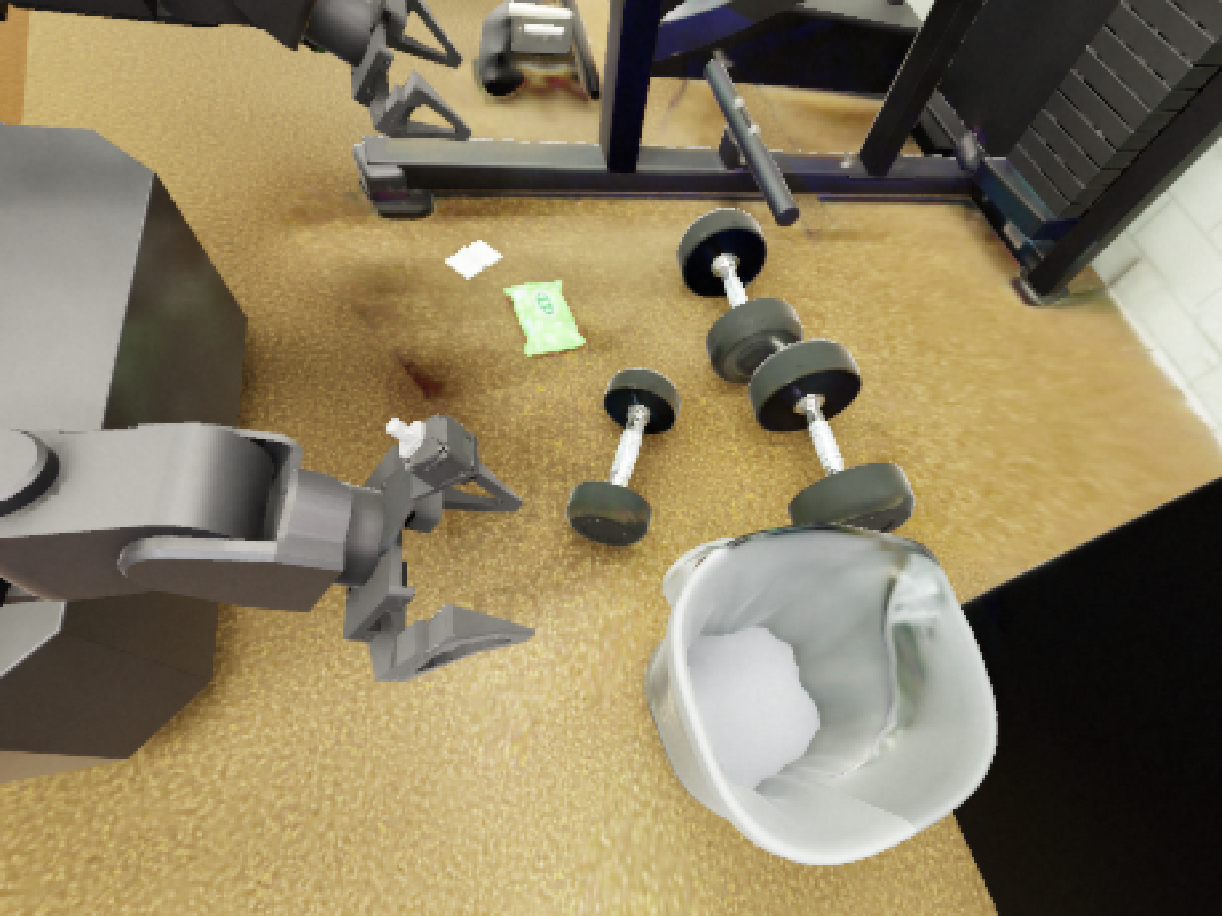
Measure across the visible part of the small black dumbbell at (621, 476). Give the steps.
True size ≈ 24.8 cm
Edge pixels: (599, 543), (655, 373)
Size in pixels = √((655 − 599)² + (543 − 373)²) = 179 px
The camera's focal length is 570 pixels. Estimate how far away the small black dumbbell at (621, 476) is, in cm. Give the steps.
Distance from the camera = focal length × true size / size in pixels = 570 × 24.8 / 179 = 79.0 cm
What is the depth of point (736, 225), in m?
0.92
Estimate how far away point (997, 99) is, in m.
1.34
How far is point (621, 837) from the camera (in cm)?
64.0
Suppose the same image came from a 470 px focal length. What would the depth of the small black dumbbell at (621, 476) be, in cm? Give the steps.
Distance from the camera = focal length × true size / size in pixels = 470 × 24.8 / 179 = 65.1 cm
